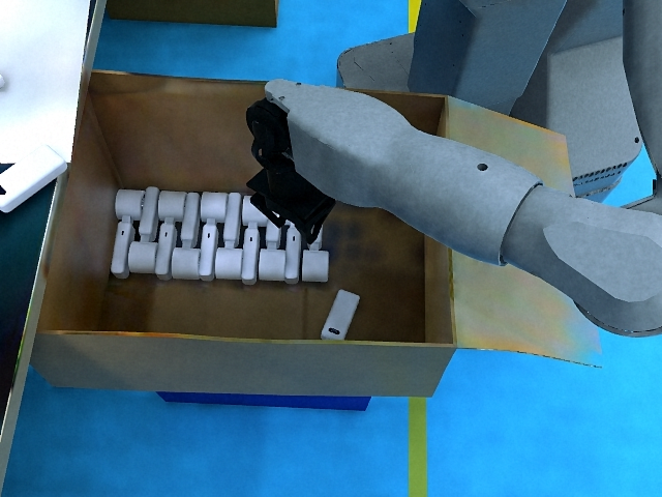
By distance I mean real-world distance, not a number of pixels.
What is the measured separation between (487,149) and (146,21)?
1200 millimetres

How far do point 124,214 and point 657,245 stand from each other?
973 millimetres

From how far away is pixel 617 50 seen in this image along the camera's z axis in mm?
1329

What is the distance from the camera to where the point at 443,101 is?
3.581 feet

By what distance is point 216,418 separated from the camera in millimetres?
1498

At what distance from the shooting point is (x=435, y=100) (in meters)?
1.089

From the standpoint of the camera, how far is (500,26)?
3.563 ft

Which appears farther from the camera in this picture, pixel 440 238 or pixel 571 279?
pixel 440 238

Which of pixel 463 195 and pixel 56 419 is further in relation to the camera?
pixel 56 419

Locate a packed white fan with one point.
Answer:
(250, 264)

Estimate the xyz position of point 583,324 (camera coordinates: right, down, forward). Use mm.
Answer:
(364, 110, 1011)

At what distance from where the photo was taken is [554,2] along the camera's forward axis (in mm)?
1075

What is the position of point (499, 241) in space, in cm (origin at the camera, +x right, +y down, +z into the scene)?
(16.1, -0.6, 67.1)

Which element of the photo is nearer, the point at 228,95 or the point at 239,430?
the point at 228,95

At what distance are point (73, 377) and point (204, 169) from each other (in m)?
0.447

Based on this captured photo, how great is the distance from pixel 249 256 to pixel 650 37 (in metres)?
0.807

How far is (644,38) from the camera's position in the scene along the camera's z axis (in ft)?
2.059

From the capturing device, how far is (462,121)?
42.30 inches
